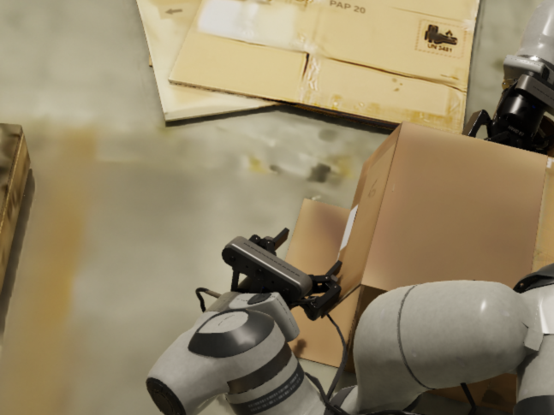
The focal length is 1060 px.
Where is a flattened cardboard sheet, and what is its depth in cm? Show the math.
Pixel: (318, 62)
Endpoints: (198, 8), (469, 63)
Apparent size = √((469 - 198)² + (63 - 8)²) = 277 px
Actual size ≈ 52.2 cm
Distance from the camera = focal length · actual size / apparent size = 1060 · 52.2 / 277 = 199.8 cm
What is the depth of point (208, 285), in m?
1.686
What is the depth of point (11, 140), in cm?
167.4
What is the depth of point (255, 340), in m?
1.224
